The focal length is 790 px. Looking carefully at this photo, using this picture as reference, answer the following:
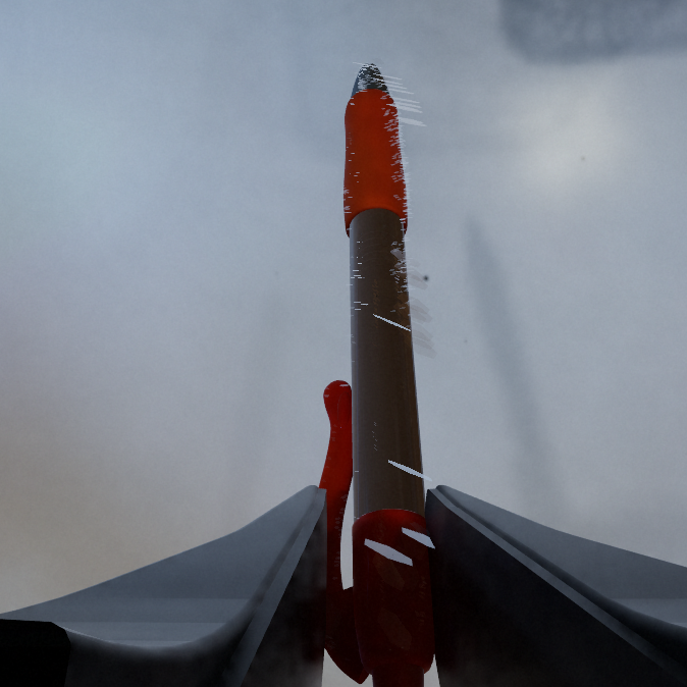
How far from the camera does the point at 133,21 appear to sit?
0.319m

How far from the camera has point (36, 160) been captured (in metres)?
0.338

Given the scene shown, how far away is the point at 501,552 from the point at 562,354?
0.219 meters

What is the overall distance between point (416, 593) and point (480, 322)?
0.625ft

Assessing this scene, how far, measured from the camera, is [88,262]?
0.331 m

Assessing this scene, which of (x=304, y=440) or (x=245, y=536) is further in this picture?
(x=304, y=440)

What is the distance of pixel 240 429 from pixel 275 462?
0.020 m

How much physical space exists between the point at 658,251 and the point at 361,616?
0.202 metres

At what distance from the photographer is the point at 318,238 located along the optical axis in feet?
0.975

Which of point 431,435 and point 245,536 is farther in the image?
point 431,435

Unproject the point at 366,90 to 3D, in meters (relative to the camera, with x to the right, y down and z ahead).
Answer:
(0.005, -0.053, 0.165)

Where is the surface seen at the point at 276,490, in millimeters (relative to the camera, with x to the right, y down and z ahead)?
(-26, 58, 308)

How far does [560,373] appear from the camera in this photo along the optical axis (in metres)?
0.271

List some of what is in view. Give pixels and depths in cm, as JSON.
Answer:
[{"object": "pen", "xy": [388, 560], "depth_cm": 9.8}]

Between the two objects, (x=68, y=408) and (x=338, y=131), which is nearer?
(x=338, y=131)

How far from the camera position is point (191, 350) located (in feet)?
1.041

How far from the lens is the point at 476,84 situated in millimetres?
276

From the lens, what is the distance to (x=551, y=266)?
27.0 cm
